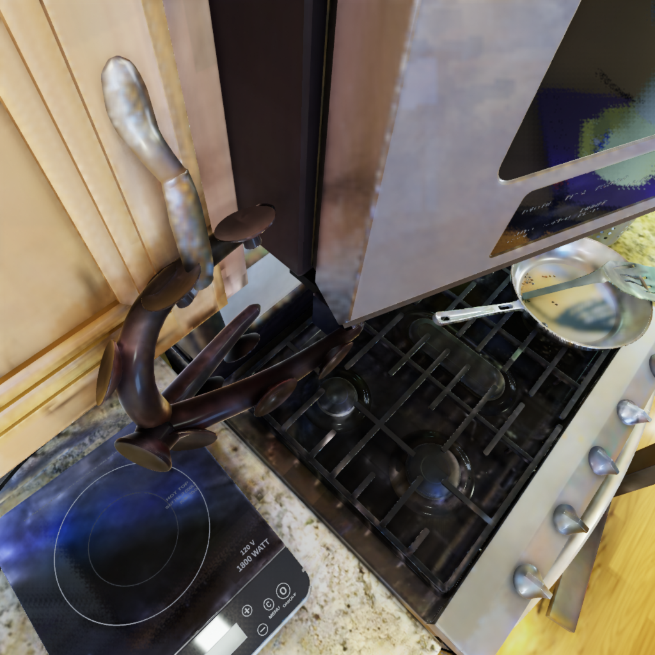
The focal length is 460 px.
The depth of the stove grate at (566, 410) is 80.3 cm.
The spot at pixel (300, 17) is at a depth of 15.6 cm.
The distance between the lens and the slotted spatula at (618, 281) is 85.3 cm.
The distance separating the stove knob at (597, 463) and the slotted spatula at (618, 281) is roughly 33.2 cm.
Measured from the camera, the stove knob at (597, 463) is 77.4 cm away.
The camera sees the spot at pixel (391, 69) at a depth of 13.3 cm.
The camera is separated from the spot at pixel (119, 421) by 76.4 cm.
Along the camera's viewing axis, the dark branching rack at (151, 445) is 21.5 cm out.
